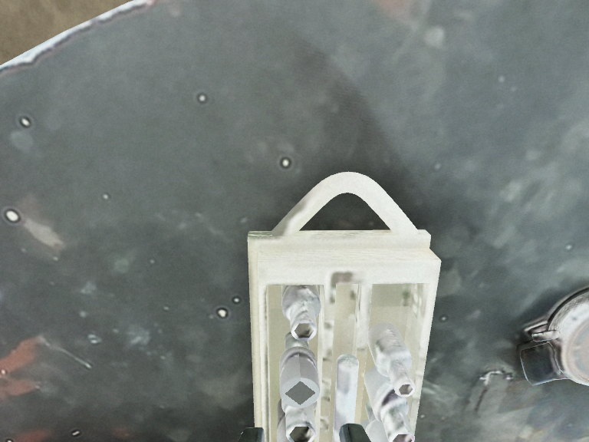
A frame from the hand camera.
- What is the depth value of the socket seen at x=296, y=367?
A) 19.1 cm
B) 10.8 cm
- B
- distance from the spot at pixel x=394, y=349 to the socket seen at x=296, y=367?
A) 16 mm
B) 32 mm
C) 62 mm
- B
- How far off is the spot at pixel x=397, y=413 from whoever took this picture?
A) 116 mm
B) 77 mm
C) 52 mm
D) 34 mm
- A
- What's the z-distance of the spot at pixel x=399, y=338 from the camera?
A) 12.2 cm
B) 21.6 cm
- A
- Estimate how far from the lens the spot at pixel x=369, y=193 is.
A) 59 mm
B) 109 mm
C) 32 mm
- B
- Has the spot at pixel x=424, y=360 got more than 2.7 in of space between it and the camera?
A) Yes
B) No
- A
